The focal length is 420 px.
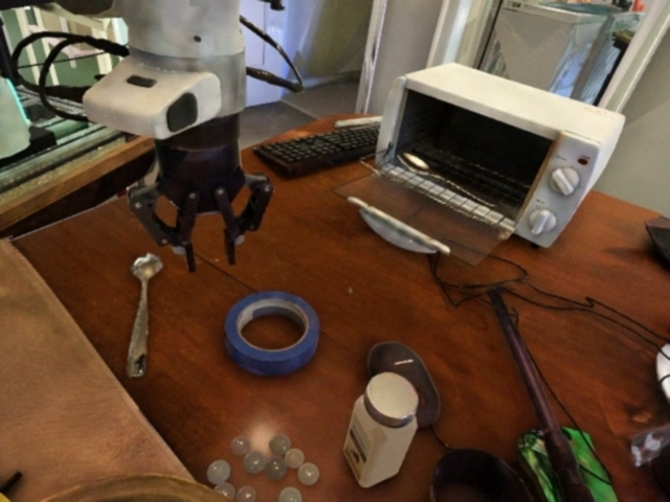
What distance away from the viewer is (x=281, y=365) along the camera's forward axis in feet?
1.467

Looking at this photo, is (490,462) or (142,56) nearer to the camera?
(142,56)

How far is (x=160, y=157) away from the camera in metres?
0.366

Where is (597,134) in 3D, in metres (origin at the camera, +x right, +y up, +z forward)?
(0.395, 0.176, 0.629)

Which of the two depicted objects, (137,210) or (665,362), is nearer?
(137,210)

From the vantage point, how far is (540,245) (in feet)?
2.290

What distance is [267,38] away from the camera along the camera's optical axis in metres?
0.440

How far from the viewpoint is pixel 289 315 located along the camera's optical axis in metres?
0.523

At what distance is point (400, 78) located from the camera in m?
0.738

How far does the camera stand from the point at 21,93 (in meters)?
0.873

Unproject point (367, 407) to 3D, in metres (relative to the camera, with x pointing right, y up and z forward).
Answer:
(0.026, -0.124, 0.331)

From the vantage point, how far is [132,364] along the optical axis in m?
0.439

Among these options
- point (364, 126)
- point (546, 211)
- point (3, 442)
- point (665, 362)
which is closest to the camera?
point (3, 442)

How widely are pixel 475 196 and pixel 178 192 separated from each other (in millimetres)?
490

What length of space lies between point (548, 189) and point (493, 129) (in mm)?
273

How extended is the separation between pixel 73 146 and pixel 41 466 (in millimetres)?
563

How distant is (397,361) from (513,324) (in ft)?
0.571
